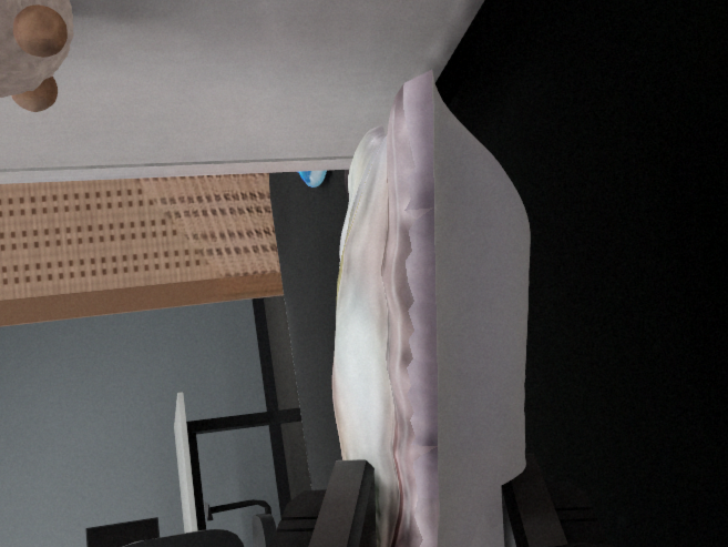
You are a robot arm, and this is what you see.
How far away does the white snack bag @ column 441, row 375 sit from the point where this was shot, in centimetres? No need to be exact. 12 cm
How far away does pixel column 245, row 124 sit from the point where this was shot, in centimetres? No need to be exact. 49 cm
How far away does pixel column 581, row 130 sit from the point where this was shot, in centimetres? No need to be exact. 43 cm
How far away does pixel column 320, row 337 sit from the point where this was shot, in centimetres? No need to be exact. 105 cm
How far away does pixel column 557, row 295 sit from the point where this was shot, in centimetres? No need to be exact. 46 cm
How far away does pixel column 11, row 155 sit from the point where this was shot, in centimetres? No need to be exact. 49 cm
